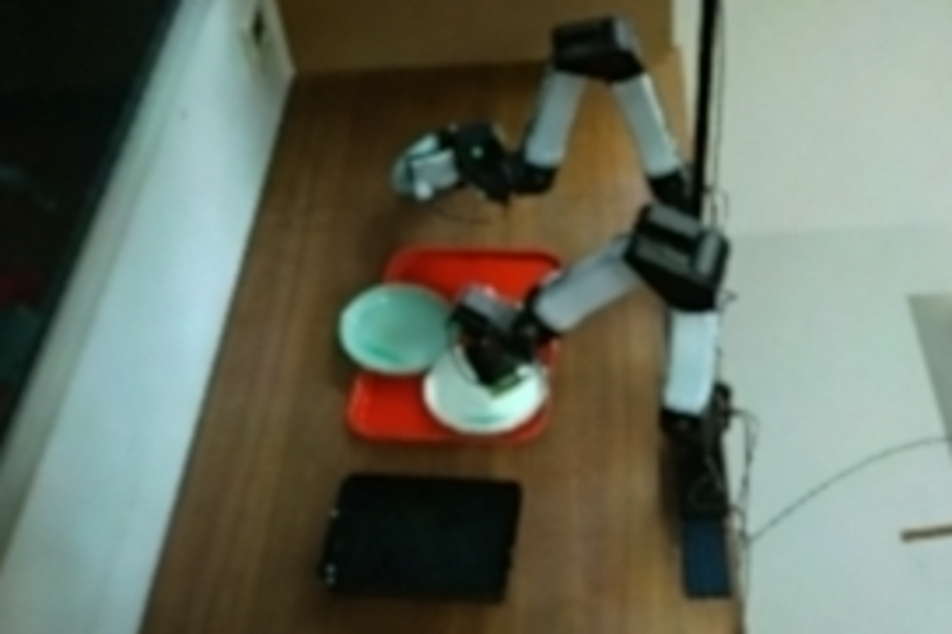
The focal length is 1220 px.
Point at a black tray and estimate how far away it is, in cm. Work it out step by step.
Location: (393, 544)
Opposite edges: (325, 532), (517, 543)
Size in pixels = sqrt((517 - 325)**2 + (543 - 532)**2) = 192 px
Actual size ~ 26.7 cm
Distance = focal length * actual size / size in pixels = 1220 * 26.7 / 192 = 169.7 cm
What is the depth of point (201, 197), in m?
1.957
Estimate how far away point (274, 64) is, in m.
2.404
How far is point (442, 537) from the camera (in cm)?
170.0
